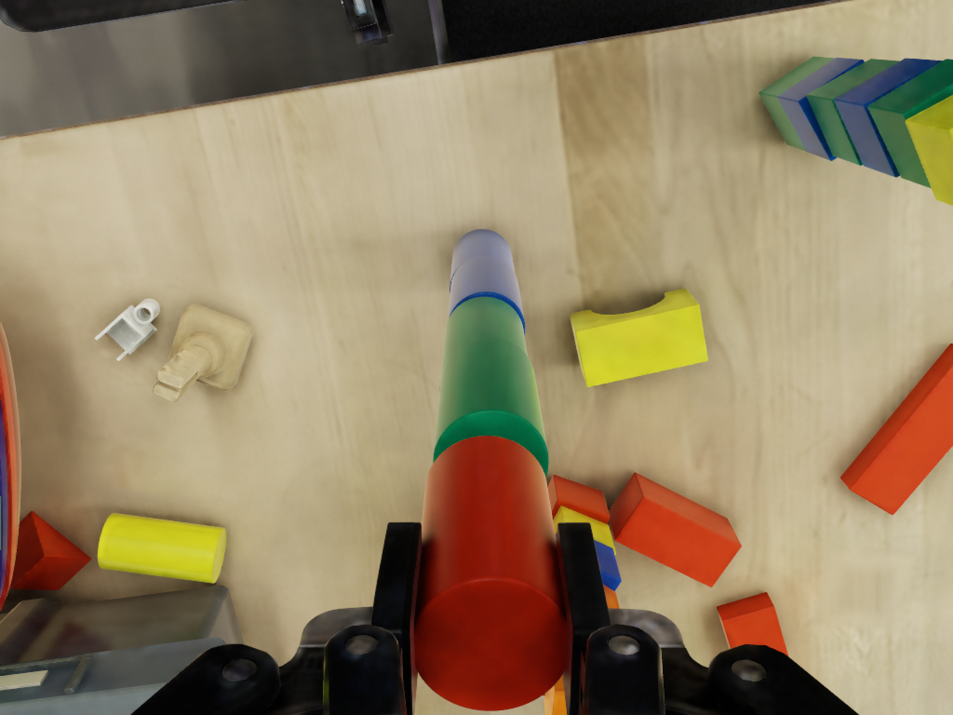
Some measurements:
With respect to the fingers, the red block located at (881, 481) is located on the right.
Ignoring sideways offset, the thick red block located at (651, 522) is ahead of the fingertips along the approach axis by 0.25 m.
The remaining forward travel before the fingers are even with the yellow arch block located at (621, 357) is 0.25 m.
The yellow cylinder located at (178, 552) lies ahead of the gripper tips, along the gripper axis, by 0.25 m.
The left-right offset of the yellow cylinder located at (178, 552) with respect to the end effector is 0.16 m left.
The approach depth from the fingertips to the red block located at (881, 481) is about 0.27 m.
